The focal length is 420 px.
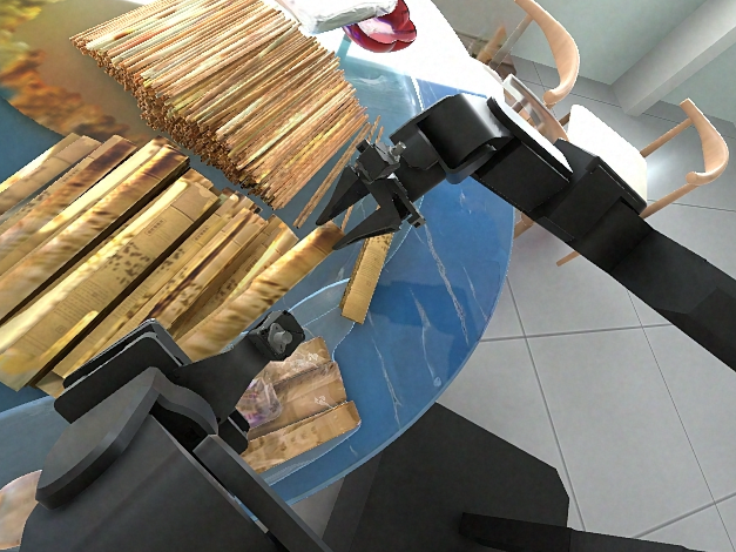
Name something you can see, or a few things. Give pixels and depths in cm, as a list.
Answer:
- chopstick sleeve (234, 316): 39.7 cm
- long golden-brown package (349, 422): 51.7 cm

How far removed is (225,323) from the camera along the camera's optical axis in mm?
392

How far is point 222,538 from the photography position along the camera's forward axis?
127 millimetres

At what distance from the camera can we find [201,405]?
23.6cm

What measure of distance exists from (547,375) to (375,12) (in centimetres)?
149.2

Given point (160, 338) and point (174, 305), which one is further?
point (174, 305)

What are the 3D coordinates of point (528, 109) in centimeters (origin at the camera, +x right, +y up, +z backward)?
(45.6, 47.2, -117.8)

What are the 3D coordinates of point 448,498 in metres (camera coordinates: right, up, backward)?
(0.210, -0.578, -1.077)

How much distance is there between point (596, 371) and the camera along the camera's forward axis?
6.022 ft

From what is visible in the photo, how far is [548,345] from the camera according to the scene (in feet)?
5.842

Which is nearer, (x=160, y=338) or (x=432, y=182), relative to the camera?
(x=160, y=338)

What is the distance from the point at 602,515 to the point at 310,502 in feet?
3.732

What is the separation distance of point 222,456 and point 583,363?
1.982m

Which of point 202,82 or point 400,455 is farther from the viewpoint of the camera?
point 400,455

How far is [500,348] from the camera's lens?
1.670 meters

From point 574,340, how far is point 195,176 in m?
1.808

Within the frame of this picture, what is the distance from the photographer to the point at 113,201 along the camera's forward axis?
0.459 m

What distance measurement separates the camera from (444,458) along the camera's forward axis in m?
1.115
